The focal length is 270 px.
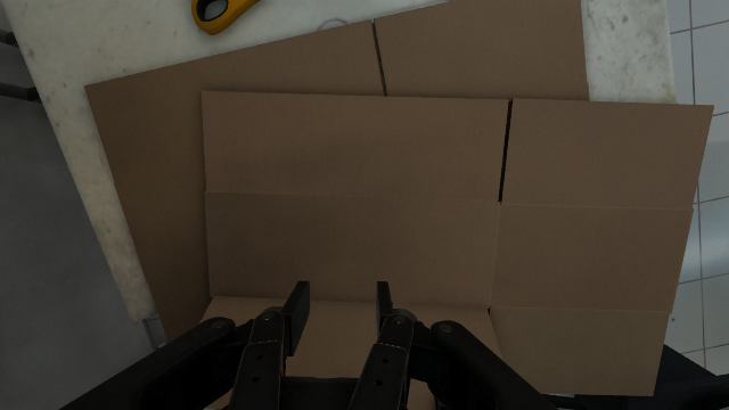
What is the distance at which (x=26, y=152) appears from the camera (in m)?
0.849

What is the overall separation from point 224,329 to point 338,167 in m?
0.220

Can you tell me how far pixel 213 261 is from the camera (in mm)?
324

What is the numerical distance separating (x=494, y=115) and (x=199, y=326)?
0.312 m

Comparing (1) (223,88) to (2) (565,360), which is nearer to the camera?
(1) (223,88)

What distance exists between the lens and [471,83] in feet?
0.975

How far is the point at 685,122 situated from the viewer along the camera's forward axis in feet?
0.959

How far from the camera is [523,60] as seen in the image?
0.292 m

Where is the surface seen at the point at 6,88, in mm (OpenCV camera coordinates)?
(-1029, -335, 775)

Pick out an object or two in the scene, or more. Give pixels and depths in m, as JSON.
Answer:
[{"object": "flat brown cardboard", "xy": [448, 41], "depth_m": 0.292}]

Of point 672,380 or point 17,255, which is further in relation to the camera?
point 17,255

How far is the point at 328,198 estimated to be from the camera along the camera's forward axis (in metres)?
0.309

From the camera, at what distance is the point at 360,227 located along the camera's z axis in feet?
1.027

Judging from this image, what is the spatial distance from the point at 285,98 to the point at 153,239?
0.784 ft

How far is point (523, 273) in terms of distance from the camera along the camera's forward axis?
31.7 cm

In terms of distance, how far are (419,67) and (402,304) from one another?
273 mm

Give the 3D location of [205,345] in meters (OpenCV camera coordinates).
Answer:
(-0.058, 0.051, 0.098)
